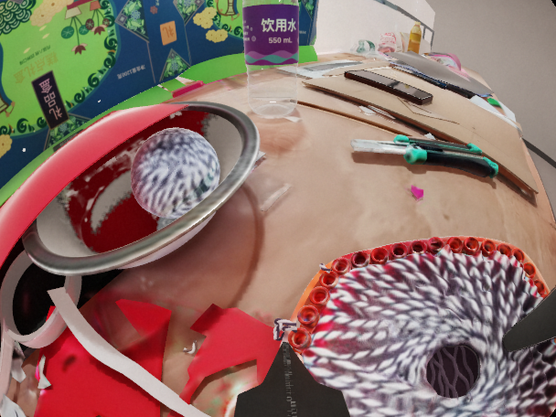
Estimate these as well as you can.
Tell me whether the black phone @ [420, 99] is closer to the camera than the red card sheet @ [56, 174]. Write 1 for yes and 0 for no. 0
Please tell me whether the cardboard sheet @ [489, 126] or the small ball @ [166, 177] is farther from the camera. the cardboard sheet
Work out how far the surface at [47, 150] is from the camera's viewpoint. ~23.1 centimetres
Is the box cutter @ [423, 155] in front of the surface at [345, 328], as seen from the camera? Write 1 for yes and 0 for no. 0
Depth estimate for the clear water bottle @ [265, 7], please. ~17.3 centimetres
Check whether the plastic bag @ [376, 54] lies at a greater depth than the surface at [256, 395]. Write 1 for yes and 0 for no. 1
